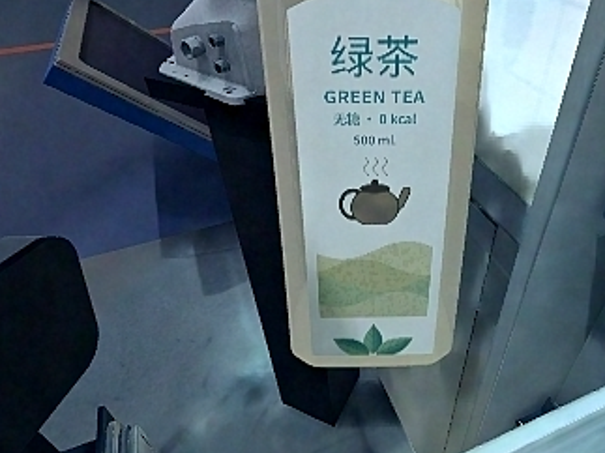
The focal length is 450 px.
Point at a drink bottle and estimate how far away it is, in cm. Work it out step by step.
Pixel: (347, 79)
Opposite edges: (267, 106), (479, 106)
Span in the image = 479 - 267 = 212 px
Physical span ~ 5.5 cm
Distance from the camera = focal length * physical span / span in the image = 450 * 5.5 / 212 = 11.7 cm
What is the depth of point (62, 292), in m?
0.06
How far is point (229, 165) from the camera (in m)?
0.63
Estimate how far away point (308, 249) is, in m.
0.13
